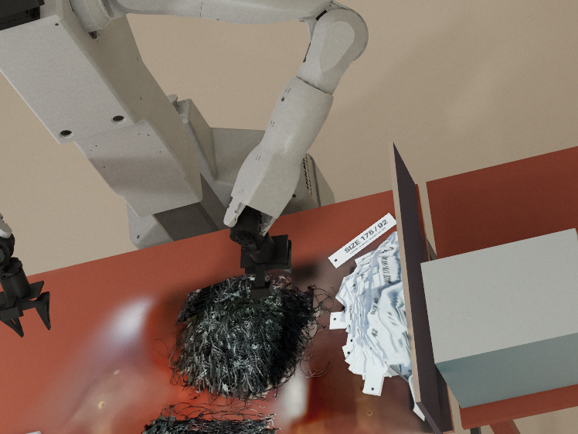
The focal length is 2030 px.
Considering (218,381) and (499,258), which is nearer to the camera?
(499,258)

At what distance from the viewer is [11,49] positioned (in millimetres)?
4037

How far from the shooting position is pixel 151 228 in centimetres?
518.2

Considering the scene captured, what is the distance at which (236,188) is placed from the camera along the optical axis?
4142 mm

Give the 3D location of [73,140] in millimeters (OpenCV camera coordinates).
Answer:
(-461, -164, 4343)

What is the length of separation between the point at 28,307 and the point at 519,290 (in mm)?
1063

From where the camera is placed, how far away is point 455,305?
4109 millimetres

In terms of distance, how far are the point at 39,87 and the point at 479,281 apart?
0.98 meters

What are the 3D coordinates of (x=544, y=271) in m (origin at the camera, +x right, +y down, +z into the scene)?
(0.515, 0.109, 4.086)

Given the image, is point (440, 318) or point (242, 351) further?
point (242, 351)

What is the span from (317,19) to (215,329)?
76.9 centimetres

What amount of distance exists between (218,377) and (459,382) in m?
0.59

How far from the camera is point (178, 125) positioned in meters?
4.65

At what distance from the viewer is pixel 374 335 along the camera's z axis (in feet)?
14.28

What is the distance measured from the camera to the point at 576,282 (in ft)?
13.30

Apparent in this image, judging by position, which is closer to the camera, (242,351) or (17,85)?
(17,85)

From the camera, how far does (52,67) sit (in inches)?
161.62
